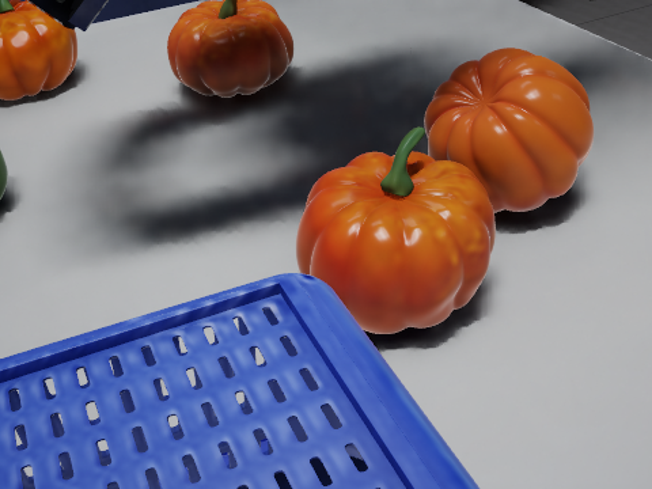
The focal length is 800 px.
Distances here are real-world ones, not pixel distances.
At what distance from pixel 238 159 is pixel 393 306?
7.53 inches

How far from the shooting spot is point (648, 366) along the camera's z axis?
31.7cm

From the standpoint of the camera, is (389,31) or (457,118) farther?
(389,31)

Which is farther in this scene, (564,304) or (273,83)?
(273,83)

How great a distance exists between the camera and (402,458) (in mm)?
150

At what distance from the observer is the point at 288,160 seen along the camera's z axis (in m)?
0.466

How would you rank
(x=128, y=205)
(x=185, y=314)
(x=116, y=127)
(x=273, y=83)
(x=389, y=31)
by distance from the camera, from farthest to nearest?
1. (x=389, y=31)
2. (x=273, y=83)
3. (x=116, y=127)
4. (x=128, y=205)
5. (x=185, y=314)

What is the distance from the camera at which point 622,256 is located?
374 mm

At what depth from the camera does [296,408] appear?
16.6 cm

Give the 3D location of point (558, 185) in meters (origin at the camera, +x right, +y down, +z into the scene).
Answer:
(0.110, -0.028, 0.377)

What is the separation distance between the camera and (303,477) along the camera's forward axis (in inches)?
5.98

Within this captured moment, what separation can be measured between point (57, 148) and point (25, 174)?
3.2cm

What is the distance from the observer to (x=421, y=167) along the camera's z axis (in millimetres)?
340

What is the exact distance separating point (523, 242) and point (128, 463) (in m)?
0.271

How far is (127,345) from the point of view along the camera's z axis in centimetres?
18.5

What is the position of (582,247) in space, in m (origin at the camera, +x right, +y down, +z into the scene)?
(0.122, 0.002, 0.381)

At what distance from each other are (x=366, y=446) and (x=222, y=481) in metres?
0.029
